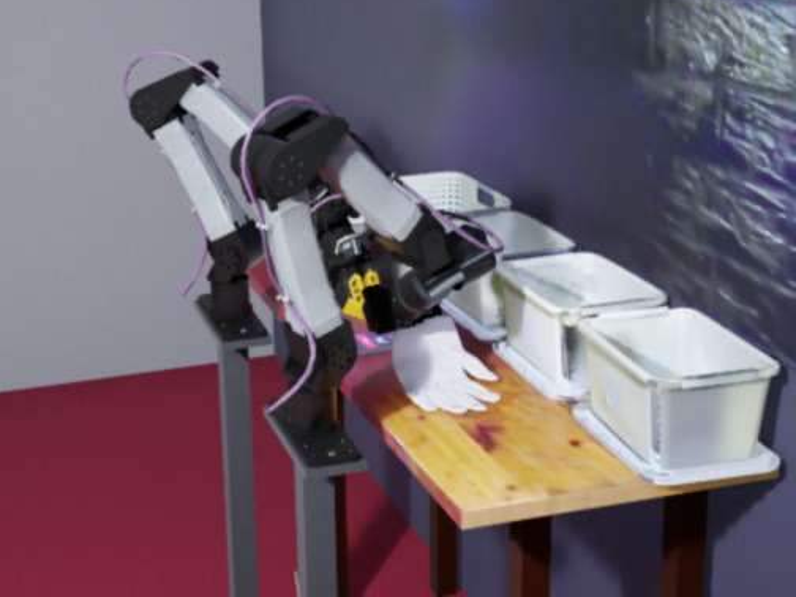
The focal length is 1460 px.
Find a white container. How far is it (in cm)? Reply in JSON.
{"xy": [665, 387], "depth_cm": 172.2}
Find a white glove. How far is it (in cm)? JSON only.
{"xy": [430, 349], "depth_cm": 207.5}
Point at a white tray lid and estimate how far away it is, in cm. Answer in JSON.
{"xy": [670, 477], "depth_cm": 175.8}
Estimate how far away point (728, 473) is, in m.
1.76
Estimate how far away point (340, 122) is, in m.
1.76
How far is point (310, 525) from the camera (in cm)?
192.4
